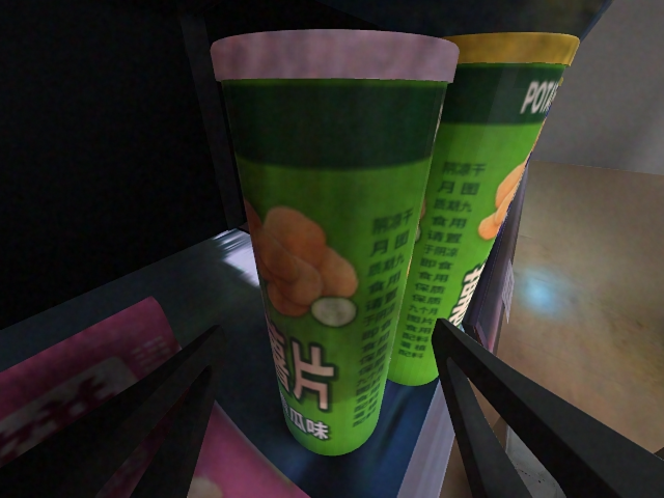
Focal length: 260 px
The camera is separated from the green chip can @ <316, 278> by 0.085 m.
The estimated depth of the point at <149, 257> from the camera is 0.329 m.
Straight-line distance, the point at <149, 257> to the green chip can @ <316, 278>: 0.335 m.
When the point at <51, 359> and the point at <457, 430> are compared by camera distance, the farther is the point at <51, 359>.
The depth at the point at <494, 173> is 0.111 m.
The distance between the camera and the point at <417, 273> comes out to 0.144 m.
A straight line from the point at <51, 359> to the point at <417, 273> would be 0.191 m long.
The point at <512, 131> lies at roughly 0.102 m from the camera.
